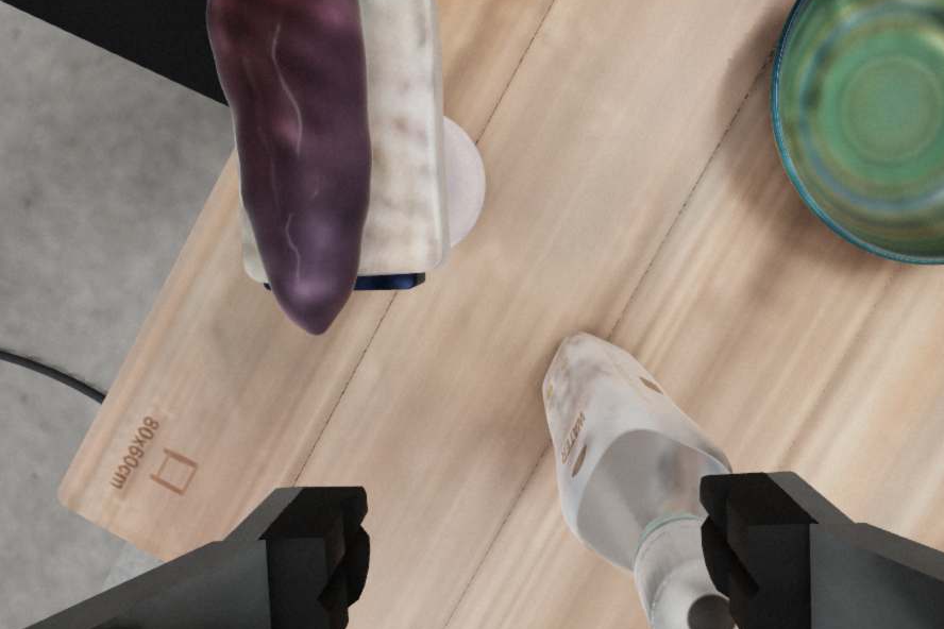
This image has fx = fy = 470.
- In image terms, is the translucent bottle at <596, 410> left of the end effector? Return JSON.
- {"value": false}
- How far does the TCP still need to travel forward to reach the level of the translucent bottle at <596, 410> (mm)? Return JSON.
- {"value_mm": 109}
- In the wrist cam view, is the green bowl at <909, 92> up or down from where the gripper points, and by how much (mm)? Return JSON. Count down as positive.
- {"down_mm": -149}
- can u tell if the green bowl is left or right of gripper
Return JSON.
- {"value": "right"}
- Would the hand remain short of the green bowl following a 400 millimetres forward move along its axis? Return JSON.
- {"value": false}
- The point at <435, 447> closer than 200 millimetres to the fingertips? Return JSON.
- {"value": false}
- In this wrist-cam shot, is the point at <389, 62> on the left or the right side of the fingers? Return JSON.
- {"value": "left"}
